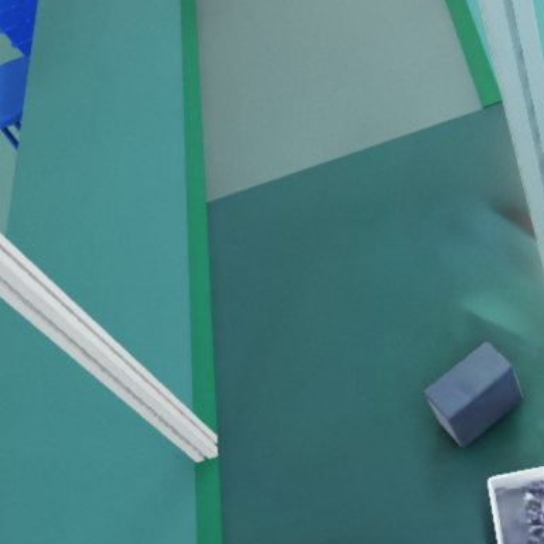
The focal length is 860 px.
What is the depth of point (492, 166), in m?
1.614
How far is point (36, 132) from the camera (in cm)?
209.6
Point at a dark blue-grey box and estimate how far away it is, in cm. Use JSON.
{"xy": [475, 382], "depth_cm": 125.2}
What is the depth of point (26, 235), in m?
1.893
